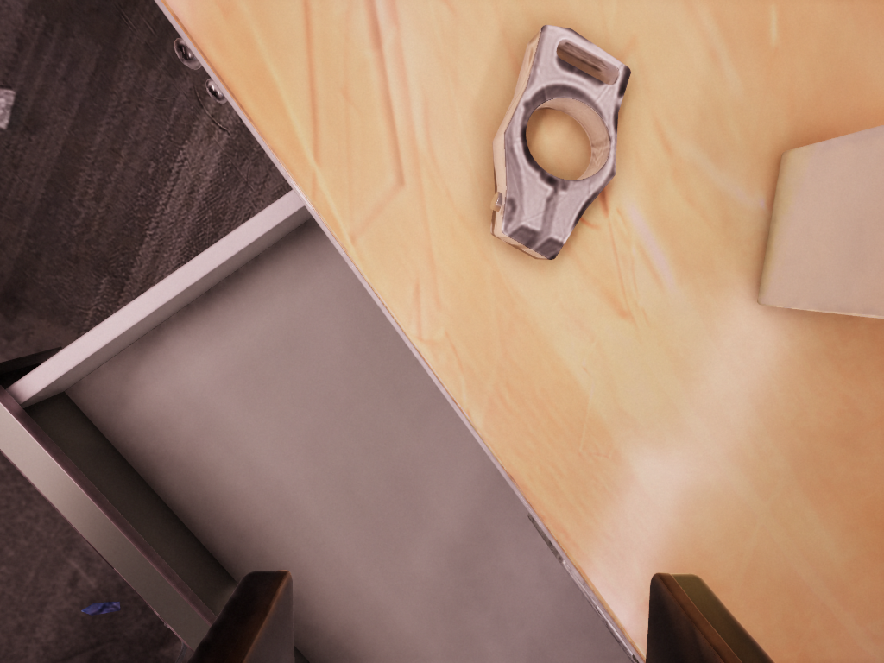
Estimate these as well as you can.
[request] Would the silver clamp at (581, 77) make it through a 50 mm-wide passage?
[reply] yes
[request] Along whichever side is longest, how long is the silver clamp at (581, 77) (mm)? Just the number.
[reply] 54
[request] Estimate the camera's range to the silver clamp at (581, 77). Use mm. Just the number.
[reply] 137
